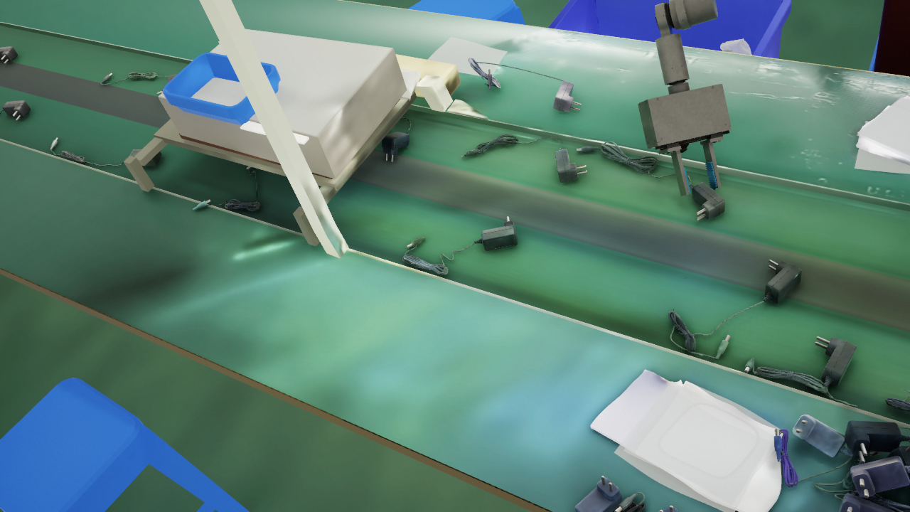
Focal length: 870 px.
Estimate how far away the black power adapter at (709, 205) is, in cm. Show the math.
Physical size ≈ 6.5 cm
Edge pixels: (705, 183), (712, 218)
Apparent size = √((712 − 705)² + (218 − 183)²) = 36 px
Distance = focal length × physical size ÷ apparent size = 870 × 6.5 ÷ 36 = 157.1 cm
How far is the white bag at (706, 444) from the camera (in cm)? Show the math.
Physical size ≈ 15.9 cm
Edge pixels: (649, 412), (752, 470)
Apparent size = √((752 − 649)² + (470 − 412)²) = 118 px
Distance = focal length × physical size ÷ apparent size = 870 × 15.9 ÷ 118 = 117.2 cm
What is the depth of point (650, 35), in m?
2.255
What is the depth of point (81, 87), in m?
2.337
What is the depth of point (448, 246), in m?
1.622
